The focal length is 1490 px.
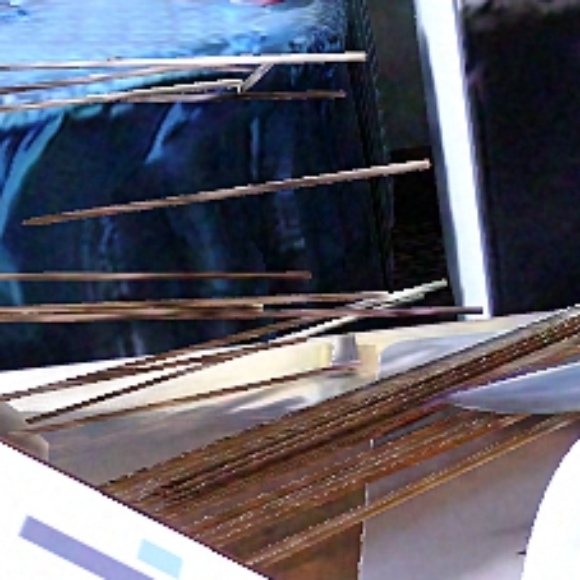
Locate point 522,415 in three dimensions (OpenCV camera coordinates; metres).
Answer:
(0.079, 0.043, 0.509)

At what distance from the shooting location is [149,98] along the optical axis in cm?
52.6

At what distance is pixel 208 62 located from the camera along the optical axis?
49.9 cm

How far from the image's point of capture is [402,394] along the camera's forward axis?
524 millimetres

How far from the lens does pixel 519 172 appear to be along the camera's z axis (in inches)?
33.27

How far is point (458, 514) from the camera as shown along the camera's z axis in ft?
1.51

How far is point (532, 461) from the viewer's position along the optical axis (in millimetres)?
485

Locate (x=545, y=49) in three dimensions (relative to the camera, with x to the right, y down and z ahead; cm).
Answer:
(14.1, -13.2, 82.0)

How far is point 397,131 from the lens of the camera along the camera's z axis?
2.11 metres

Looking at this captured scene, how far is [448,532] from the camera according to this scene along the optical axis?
450mm

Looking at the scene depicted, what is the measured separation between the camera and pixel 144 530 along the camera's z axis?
0.38m

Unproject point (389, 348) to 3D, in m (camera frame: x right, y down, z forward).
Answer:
(0.040, 0.023, 0.591)
